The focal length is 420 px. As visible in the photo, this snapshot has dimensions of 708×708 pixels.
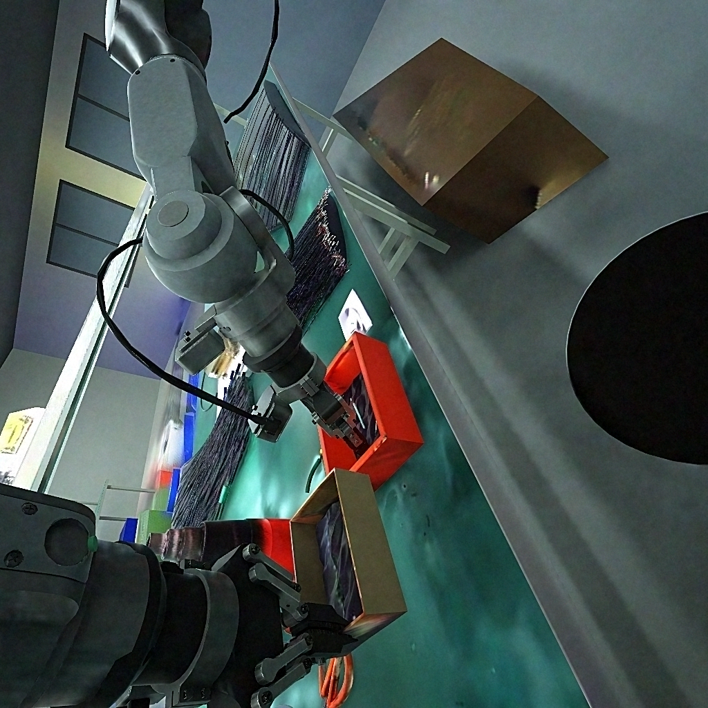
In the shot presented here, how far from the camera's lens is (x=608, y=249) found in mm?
1157

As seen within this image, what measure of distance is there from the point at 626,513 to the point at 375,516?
874mm

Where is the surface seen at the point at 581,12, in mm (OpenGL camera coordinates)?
(807, 1213, -1485)

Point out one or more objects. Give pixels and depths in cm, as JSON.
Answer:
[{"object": "orange scissors", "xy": [326, 682], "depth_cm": 50.1}, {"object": "white paper sheet", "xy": [347, 317], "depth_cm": 72.8}, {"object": "cardboard box", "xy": [375, 588], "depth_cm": 30.7}]

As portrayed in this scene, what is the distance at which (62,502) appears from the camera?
6.07 inches

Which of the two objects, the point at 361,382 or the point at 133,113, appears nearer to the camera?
the point at 133,113

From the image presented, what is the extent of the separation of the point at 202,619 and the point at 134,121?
42.0cm

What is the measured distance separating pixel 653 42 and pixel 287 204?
115.8 cm

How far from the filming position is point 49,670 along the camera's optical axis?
0.490ft

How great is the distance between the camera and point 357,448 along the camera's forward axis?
19.55 inches

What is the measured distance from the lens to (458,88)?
1417mm

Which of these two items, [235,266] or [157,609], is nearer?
[157,609]

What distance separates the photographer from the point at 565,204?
1.324m

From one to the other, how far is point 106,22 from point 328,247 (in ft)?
1.425

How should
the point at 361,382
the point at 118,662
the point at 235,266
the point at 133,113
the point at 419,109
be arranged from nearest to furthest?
the point at 118,662, the point at 235,266, the point at 133,113, the point at 361,382, the point at 419,109

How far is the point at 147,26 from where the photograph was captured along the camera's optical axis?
460mm

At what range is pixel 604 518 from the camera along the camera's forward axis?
0.987m

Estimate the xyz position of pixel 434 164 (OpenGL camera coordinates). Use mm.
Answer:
(273, 644, -1418)
